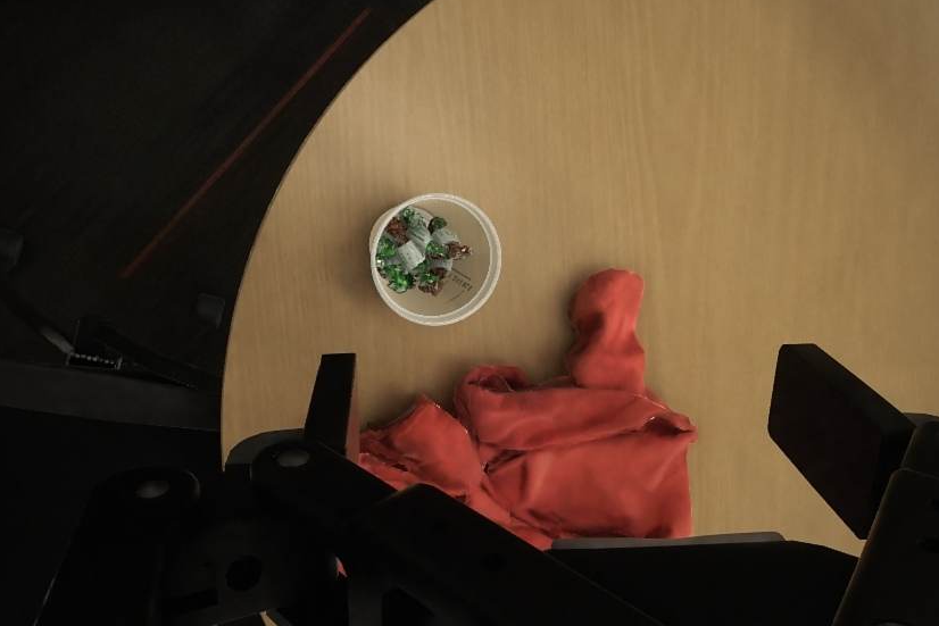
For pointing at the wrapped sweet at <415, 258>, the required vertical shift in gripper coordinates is down.
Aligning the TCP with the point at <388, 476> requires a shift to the left.
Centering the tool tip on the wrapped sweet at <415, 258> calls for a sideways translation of 2.2cm left.
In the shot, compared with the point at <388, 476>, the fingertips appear higher.
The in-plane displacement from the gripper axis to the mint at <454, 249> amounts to 0.7cm right and 9.9cm down.
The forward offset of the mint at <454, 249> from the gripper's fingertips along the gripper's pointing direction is 41.7cm.
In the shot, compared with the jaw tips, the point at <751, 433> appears lower.
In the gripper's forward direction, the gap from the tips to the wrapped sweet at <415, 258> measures 42.2cm.
